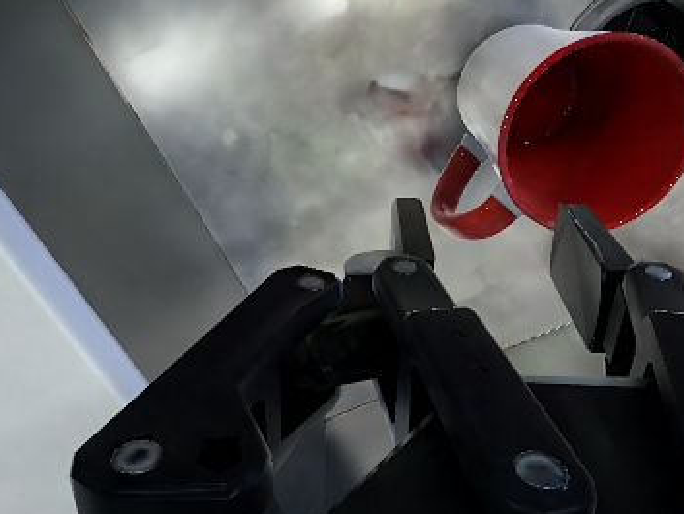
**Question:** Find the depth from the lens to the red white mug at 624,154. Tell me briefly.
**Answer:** 305 mm, roughly.

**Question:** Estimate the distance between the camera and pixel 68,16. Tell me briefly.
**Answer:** About 327 mm.

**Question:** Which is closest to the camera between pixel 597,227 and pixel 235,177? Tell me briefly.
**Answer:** Pixel 597,227 is closest.

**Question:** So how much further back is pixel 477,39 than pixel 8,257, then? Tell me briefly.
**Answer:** Looks like 134 mm.

